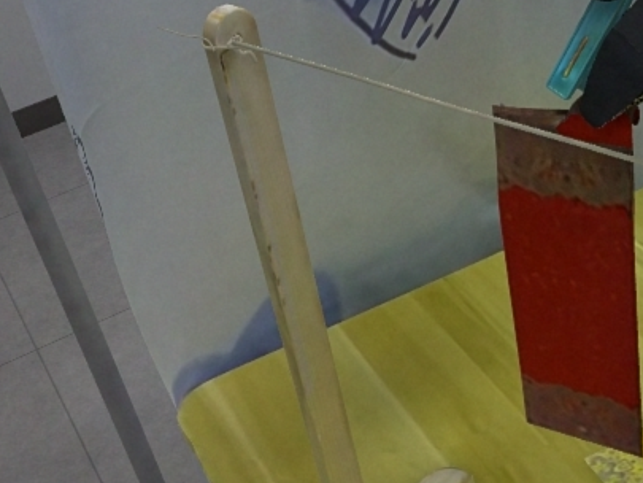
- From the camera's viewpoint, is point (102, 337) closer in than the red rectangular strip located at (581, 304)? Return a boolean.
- False
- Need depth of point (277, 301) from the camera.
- ~69.5 centimeters
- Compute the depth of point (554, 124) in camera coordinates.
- ~51.4 centimeters
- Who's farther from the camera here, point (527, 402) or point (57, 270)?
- Point (57, 270)
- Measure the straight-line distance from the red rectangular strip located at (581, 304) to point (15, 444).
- ~183.3 centimeters
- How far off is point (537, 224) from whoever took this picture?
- ~55.6 centimeters
